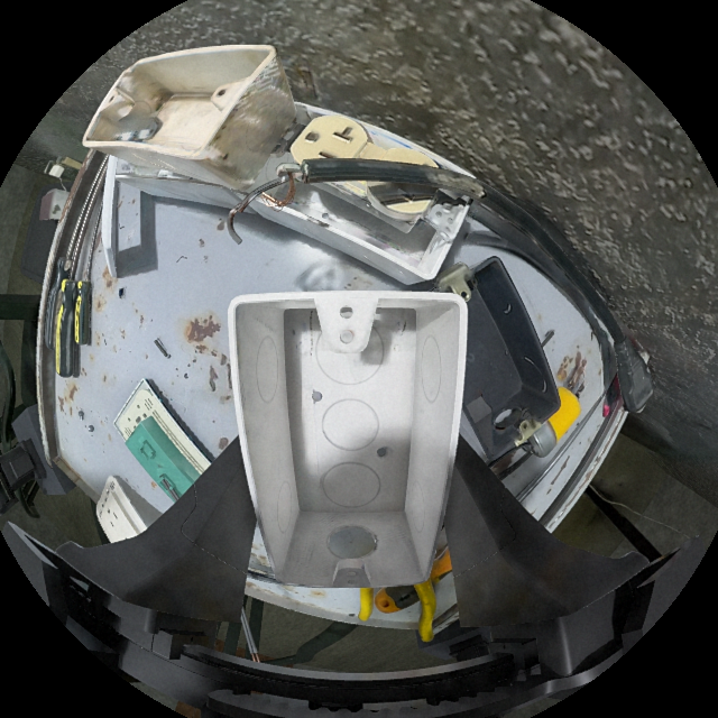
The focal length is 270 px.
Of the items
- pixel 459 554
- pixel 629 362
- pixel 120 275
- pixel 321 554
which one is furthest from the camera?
pixel 120 275

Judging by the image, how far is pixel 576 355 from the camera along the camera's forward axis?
0.555ft

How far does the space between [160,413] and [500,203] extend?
251 millimetres

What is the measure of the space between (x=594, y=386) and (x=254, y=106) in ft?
0.952

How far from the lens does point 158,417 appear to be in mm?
163

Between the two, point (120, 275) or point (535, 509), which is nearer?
point (120, 275)

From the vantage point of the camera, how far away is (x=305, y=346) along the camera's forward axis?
0.109m

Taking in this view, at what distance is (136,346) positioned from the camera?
164mm

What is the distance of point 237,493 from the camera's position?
6.6 cm

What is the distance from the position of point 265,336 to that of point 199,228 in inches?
5.14

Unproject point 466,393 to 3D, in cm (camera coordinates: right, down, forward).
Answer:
(7.1, 2.3, 17.1)

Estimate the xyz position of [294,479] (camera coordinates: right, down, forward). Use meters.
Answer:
(-0.030, 0.057, 0.118)

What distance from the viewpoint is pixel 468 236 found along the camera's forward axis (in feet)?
0.503

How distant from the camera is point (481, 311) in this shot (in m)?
0.160

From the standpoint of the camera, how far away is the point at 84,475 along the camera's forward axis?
0.186 metres

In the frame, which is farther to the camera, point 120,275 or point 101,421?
point 101,421

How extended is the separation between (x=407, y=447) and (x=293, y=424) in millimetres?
52
